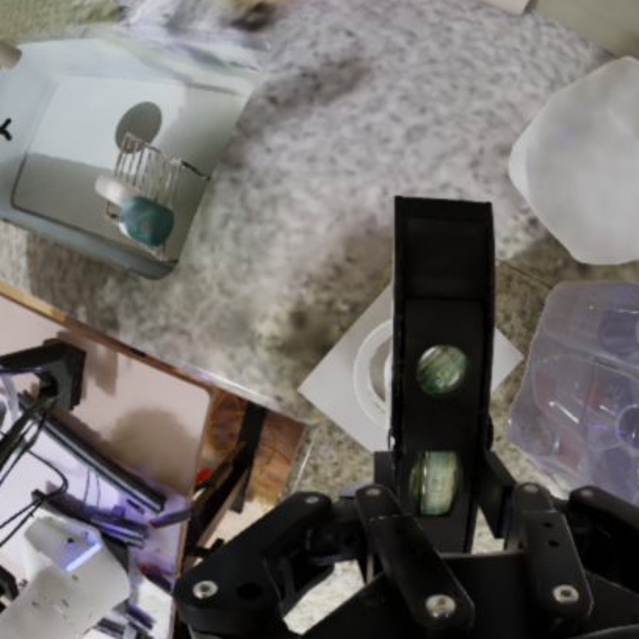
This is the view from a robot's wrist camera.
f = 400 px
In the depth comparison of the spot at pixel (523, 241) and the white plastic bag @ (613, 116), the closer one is the white plastic bag @ (613, 116).
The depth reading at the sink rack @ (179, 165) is forty-seven centimetres.
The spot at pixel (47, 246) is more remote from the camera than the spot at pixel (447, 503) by thirty-three centimetres.
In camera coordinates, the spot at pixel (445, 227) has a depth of fifteen centimetres.
